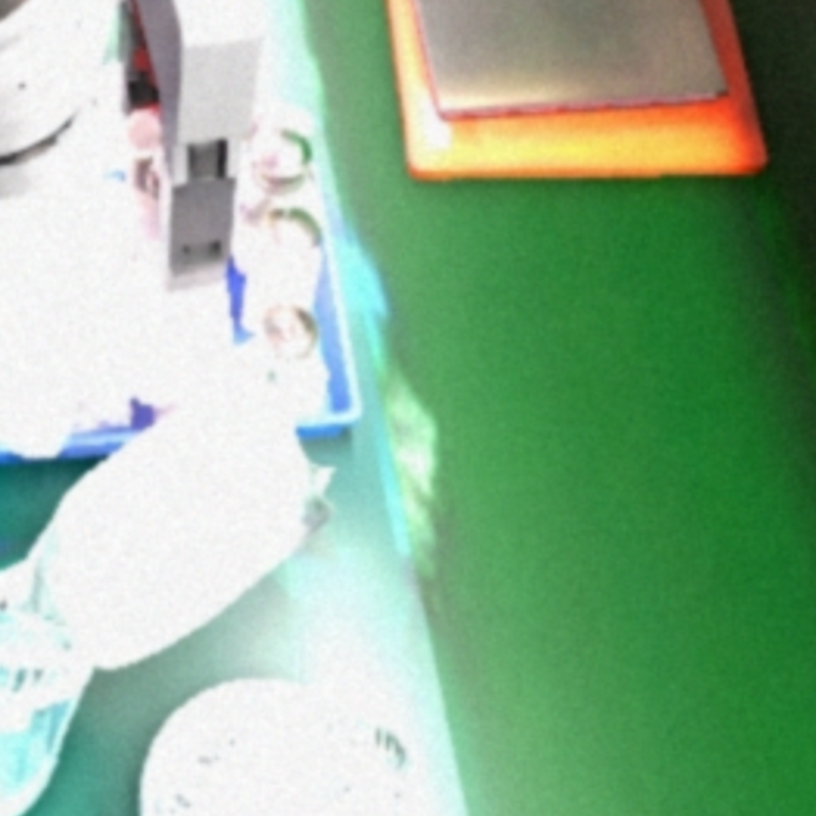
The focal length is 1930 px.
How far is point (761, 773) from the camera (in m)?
1.197
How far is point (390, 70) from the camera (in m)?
1.472
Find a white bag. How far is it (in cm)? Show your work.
Position in the image: (207, 468)
Opposite edges: (108, 457), (224, 607)
Span in pixels = √((224 - 108)² + (607 - 457)²) = 190 px
True span ≈ 11.7 cm
Distance = focal length × true span / span in pixels = 1930 × 11.7 / 190 = 118.8 cm
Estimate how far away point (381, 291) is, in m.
1.366
